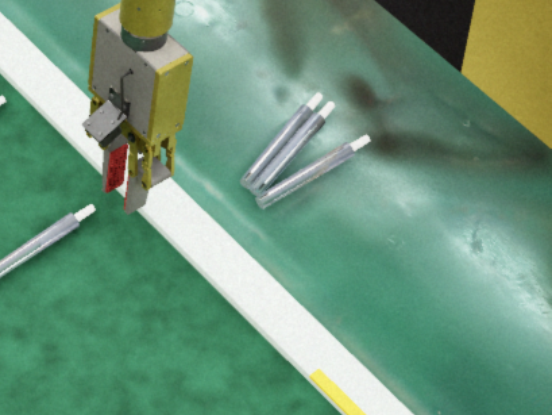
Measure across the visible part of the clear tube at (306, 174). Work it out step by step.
Physical span: about 13.6 cm
Edge pixels: (257, 205), (369, 136)
Apparent span = sqrt((369 - 257)^2 + (205 - 136)^2) = 132 px
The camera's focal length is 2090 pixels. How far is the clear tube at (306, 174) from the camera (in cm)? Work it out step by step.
Distance = focal length * physical span / apparent span = 2090 * 13.6 / 132 = 215.3 cm
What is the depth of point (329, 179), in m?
2.062
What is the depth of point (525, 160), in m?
2.058
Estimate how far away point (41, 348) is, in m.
1.976
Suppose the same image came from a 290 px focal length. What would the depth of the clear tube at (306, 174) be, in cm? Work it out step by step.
Distance = focal length * physical span / apparent span = 290 * 13.6 / 132 = 29.9 cm
